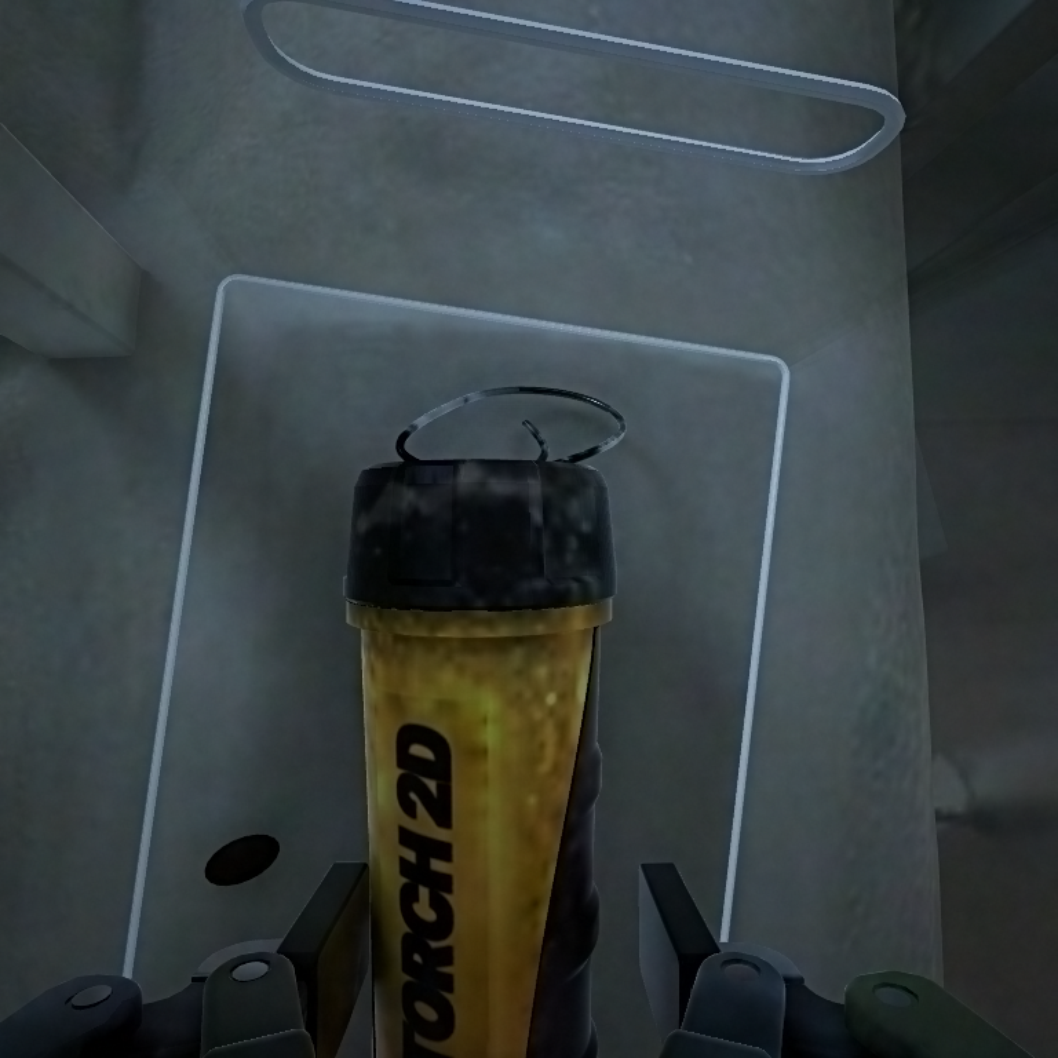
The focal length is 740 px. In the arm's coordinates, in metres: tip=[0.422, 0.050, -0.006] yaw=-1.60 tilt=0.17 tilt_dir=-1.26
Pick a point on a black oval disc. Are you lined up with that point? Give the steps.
Black oval disc: at (230, 860)
Going straight down, the gripper lands at: (498, 880)
Offset right in the picture: about -0.059 m
Offset up in the picture: about 0.003 m
Picture right, in the arm's axes = (cos(yaw), sin(yaw)) = (cos(-1.60), sin(-1.60)) = (-0.029, -1.000)
Picture up, in the arm's axes = (-sin(yaw), cos(yaw)) = (1.000, -0.029)
Move = offset right * picture right + offset up * picture up = -0.059 * (-0.029, -1.000) + 0.003 * (1.000, -0.029) = (0.005, 0.059) m
Target = tip + move = (0.422, 0.050) + (0.005, 0.059) = (0.427, 0.109) m
Distance to move = sqrt(0.005^2 + 0.059^2) = 0.059 m
Lined up (within 0.02 m)? 0.059 >= 0.02, so no
